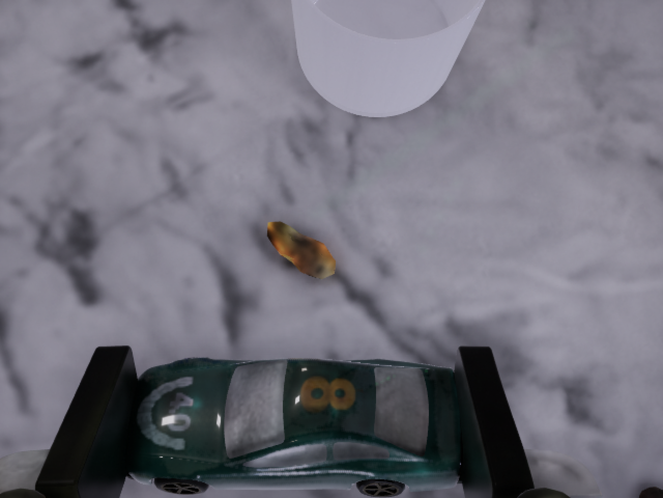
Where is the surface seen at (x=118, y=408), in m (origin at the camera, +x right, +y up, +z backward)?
(-0.042, -0.031, -0.136)

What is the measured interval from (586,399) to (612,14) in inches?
4.40

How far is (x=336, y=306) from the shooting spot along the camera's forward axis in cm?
19.0

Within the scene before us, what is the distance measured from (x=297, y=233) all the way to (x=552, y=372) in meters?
0.08

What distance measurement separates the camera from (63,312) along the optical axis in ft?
0.62

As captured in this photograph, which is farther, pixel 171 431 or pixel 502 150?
pixel 502 150

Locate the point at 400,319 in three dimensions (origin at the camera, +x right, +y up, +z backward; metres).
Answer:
(0.019, -0.019, -0.189)

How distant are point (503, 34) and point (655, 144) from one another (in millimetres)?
53

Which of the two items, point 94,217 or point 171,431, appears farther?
point 94,217

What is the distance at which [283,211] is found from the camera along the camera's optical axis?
194 mm

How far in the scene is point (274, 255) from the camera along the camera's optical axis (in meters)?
0.19

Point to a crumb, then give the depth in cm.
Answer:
(307, 252), 18.8 cm

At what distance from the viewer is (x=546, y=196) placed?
19.5cm

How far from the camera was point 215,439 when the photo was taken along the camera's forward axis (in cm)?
13.9

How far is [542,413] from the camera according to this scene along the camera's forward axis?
0.608ft

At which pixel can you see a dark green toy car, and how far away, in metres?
[399, 443], 0.136 metres

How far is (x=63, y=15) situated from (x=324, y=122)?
83mm

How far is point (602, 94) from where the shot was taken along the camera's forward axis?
20.0 centimetres
